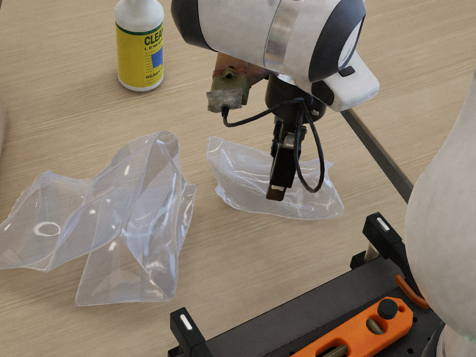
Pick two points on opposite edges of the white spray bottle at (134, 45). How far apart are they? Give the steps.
True size ≈ 6.5 cm
Endpoints: (116, 45), (163, 45)
Apparent size = 163 − 116 = 47 px
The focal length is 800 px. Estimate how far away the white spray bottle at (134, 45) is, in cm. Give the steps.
Depth = focal length × true size / apparent size = 800 × 6.5 / 47 = 110.6 cm
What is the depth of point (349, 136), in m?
1.140
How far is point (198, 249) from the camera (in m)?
0.998
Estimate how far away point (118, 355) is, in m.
0.898
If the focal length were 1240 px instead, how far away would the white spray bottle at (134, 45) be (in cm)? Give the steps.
Depth = focal length × true size / apparent size = 1240 × 6.5 / 47 = 171.5 cm
